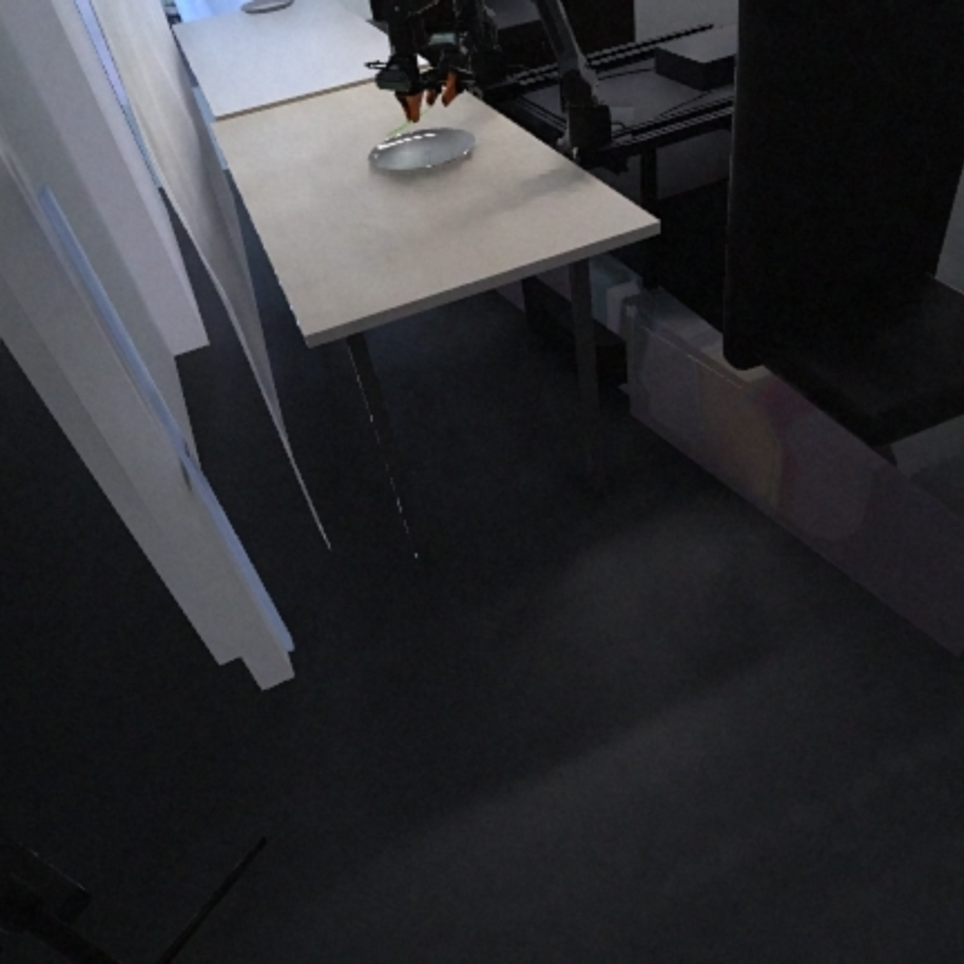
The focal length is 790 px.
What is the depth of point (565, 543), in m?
1.946
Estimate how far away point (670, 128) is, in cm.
182.6
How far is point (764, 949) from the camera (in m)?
1.253
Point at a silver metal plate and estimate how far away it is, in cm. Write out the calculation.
Pixel: (391, 157)
Endpoints: (368, 157), (475, 143)
Apparent span = √((475 − 368)² + (157 − 143)²) = 108 px
True span ≈ 26.5 cm
Depth = focal length × true span ÷ apparent span = 790 × 26.5 ÷ 108 = 193.8 cm
